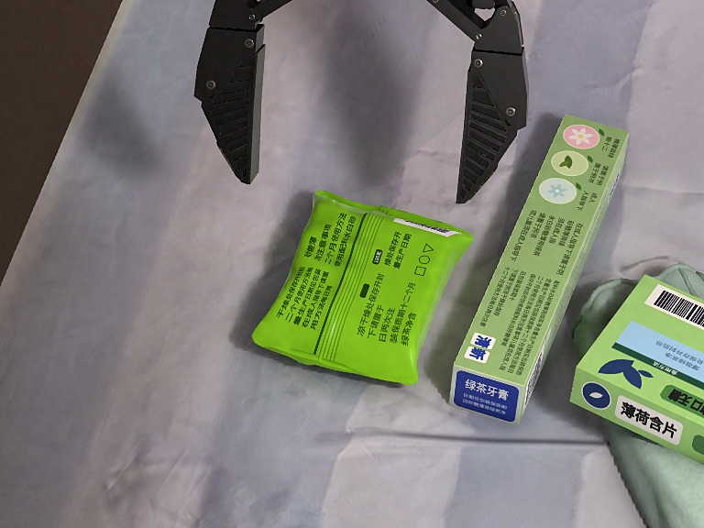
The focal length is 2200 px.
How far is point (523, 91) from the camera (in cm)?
104.0
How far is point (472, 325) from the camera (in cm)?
108.0
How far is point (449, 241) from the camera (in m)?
1.128
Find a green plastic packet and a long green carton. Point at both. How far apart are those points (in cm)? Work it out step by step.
Green plastic packet: at (401, 266), depth ≈ 111.2 cm
Long green carton: at (500, 385), depth ≈ 106.1 cm
Offset in the image plane ≈ 7.4 cm
Depth offset = 111.2 − 106.1 = 5.1 cm
Straight-line distance = √(offset in the image plane² + depth offset²) = √(7.4² + 5.1²) = 9.0 cm
